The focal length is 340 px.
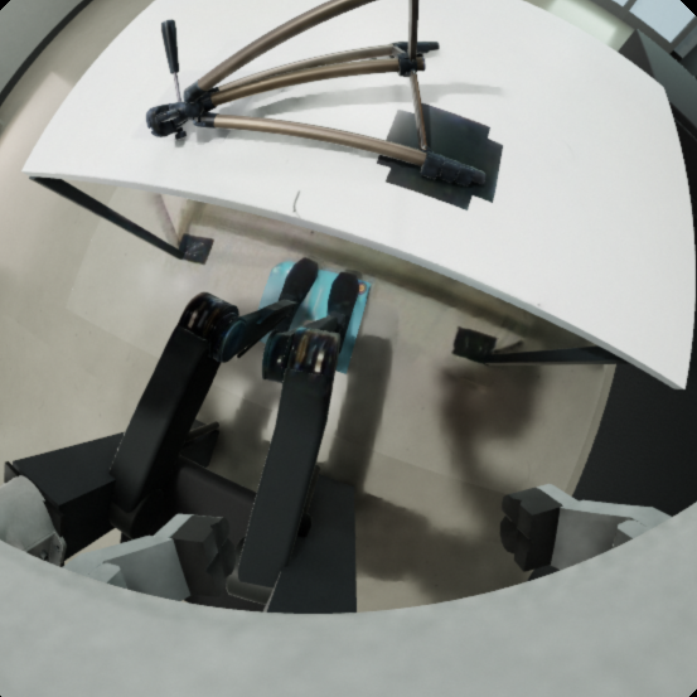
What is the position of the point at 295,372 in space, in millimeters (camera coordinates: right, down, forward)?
(-86, 39, 542)

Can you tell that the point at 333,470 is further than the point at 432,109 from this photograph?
Yes

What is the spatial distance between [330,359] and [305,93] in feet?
1.365

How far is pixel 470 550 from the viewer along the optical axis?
104.7 cm

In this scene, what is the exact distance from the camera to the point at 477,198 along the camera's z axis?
1.182 feet

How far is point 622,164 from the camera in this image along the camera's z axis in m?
0.365

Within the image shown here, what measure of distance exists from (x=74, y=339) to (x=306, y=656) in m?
1.596

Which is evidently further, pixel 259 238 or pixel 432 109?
pixel 259 238

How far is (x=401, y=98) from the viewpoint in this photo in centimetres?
37.0

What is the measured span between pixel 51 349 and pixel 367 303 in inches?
56.18

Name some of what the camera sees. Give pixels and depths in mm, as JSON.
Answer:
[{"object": "tripod", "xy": [303, 71], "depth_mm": 294}]

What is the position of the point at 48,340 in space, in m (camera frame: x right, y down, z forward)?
(-1.381, -0.041, 1.108)

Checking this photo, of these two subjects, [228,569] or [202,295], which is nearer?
[228,569]

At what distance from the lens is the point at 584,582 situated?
0.028 m

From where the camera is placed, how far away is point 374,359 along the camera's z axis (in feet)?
3.581

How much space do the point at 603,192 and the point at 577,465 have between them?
112.2 cm

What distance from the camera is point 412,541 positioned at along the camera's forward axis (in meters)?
1.053

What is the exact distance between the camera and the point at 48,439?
1.082 meters
